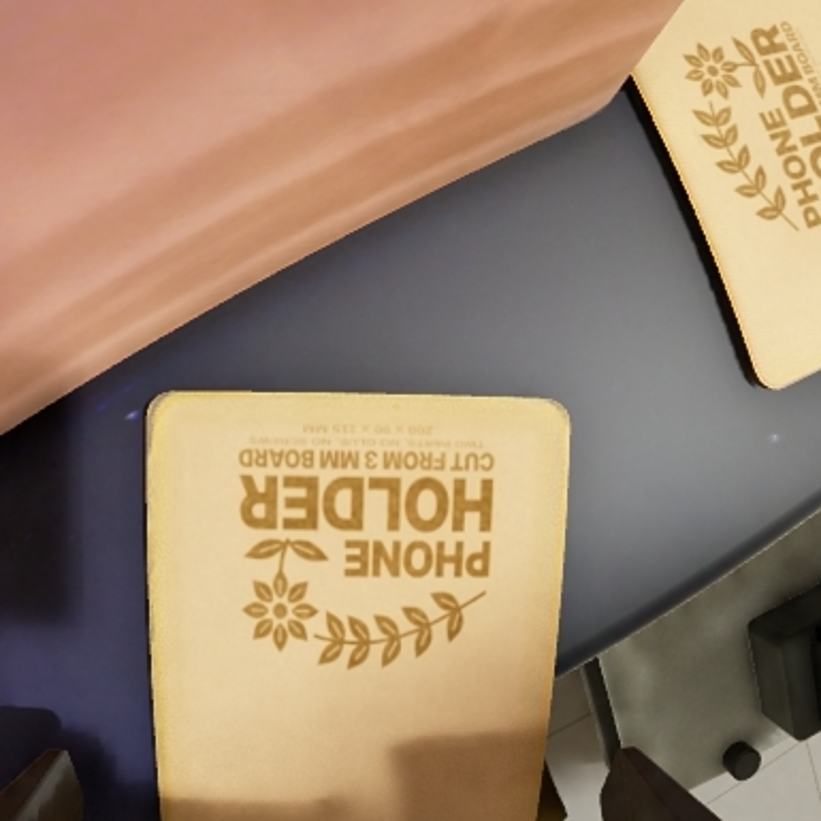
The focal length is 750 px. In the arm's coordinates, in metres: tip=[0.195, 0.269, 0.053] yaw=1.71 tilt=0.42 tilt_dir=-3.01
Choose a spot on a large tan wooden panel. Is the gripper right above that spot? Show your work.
Large tan wooden panel: pixel (817, 111)
Where the gripper would land: (342, 762)
Offset right in the image ≈ 0.091 m
Offset up in the image ≈ 0.119 m
Image right, in the arm's axes = (cos(yaw), sin(yaw)) = (cos(1.71), sin(1.71)) = (-0.139, 0.990)
Image up, in the arm's axes = (-sin(yaw), cos(yaw)) = (-0.990, -0.139)
Move = offset right × image right + offset up × image up = 0.091 × (-0.139, 0.990) + 0.119 × (-0.990, -0.139) = (-0.130, 0.074) m
Target = tip + move = (0.195, 0.269) + (-0.130, 0.074) = (0.065, 0.343) m
Distance to move = √((-0.130)² + 0.074²) = 0.150 m
Lined up (within 0.02 m)? 0.150 ≥ 0.02, so no
